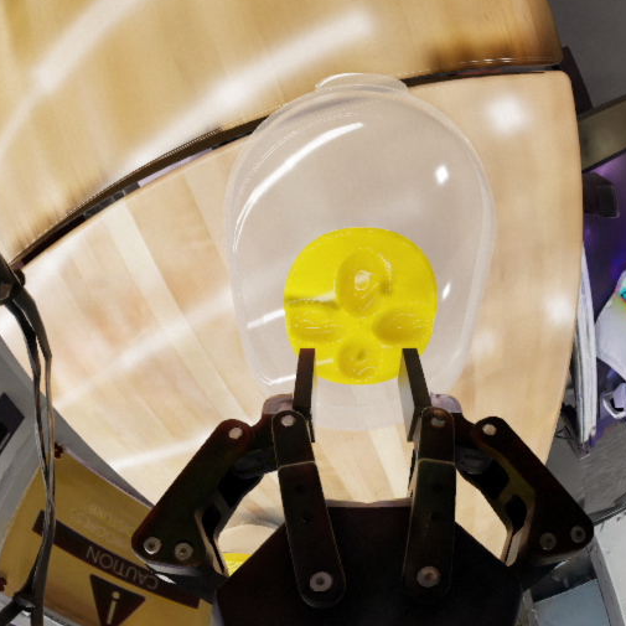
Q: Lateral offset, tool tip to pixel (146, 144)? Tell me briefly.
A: Maybe 132 mm to the left.
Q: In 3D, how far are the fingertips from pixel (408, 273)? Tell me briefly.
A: About 54 mm straight-line.
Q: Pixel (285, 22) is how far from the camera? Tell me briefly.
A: 139 mm, roughly.
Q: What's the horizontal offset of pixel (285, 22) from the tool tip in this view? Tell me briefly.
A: Estimate: 39 mm to the left.
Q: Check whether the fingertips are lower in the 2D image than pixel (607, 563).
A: No.
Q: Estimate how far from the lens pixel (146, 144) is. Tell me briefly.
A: About 174 mm.
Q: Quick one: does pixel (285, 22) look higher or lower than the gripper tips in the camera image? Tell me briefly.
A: Pixel (285, 22) is higher in the camera image.
